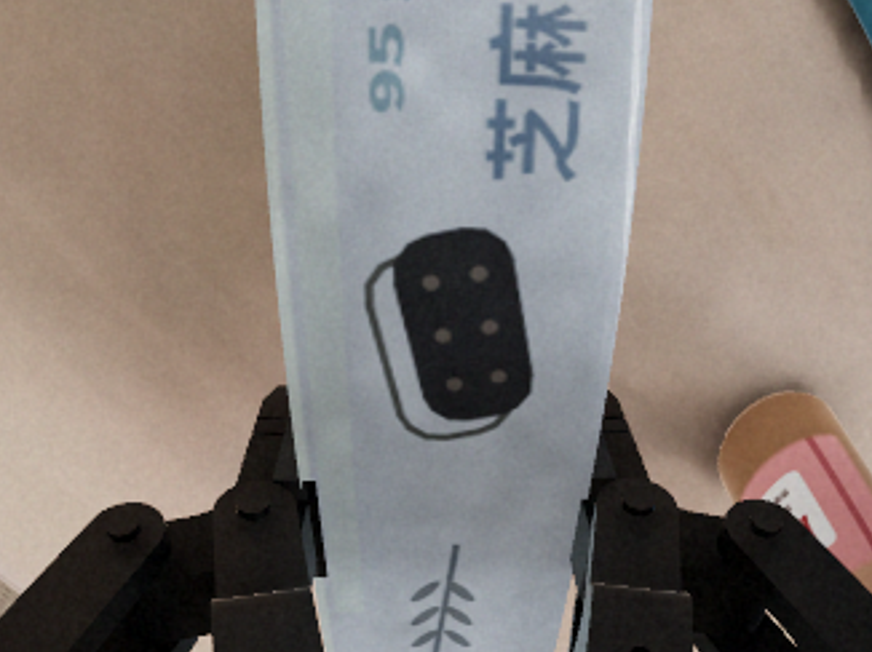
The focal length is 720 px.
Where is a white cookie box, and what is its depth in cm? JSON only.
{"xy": [477, 426], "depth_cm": 9.9}
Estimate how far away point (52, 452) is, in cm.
26.2
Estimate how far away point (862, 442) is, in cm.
26.8
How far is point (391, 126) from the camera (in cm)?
7.9
